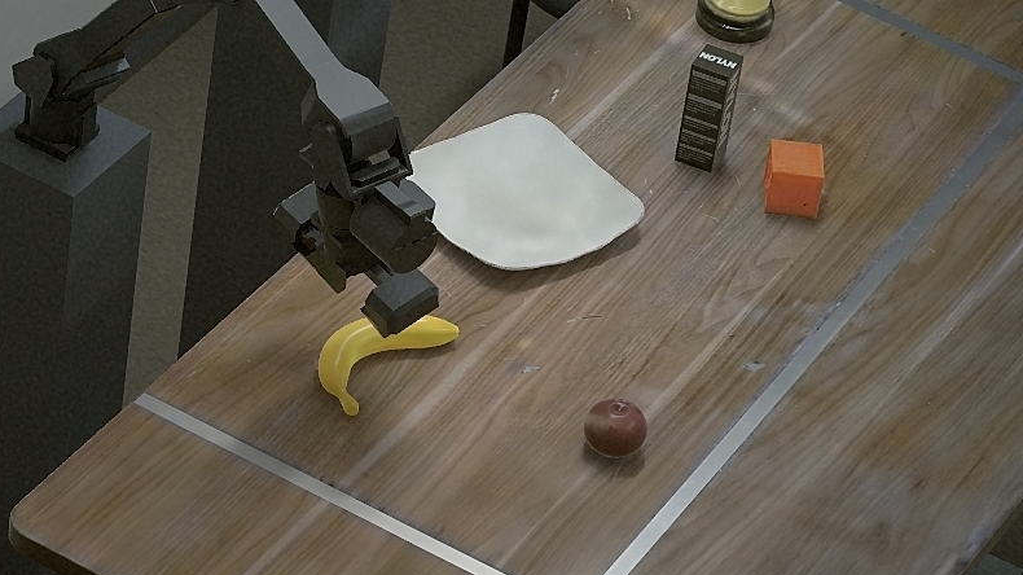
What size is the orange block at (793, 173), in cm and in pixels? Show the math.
Real size ≈ 7.6 cm
Endpoints: (789, 216), (797, 142)
Size in pixels = √((797 − 789)² + (216 − 142)²) = 74 px
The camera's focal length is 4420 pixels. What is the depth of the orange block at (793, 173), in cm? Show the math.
Depth = focal length × real size ÷ size in pixels = 4420 × 7.6 ÷ 74 = 453.9 cm
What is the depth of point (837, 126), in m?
4.64
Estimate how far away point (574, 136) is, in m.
4.57
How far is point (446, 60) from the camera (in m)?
6.16
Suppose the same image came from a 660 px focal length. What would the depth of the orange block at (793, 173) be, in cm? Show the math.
Depth = focal length × real size ÷ size in pixels = 660 × 7.6 ÷ 74 = 67.8 cm
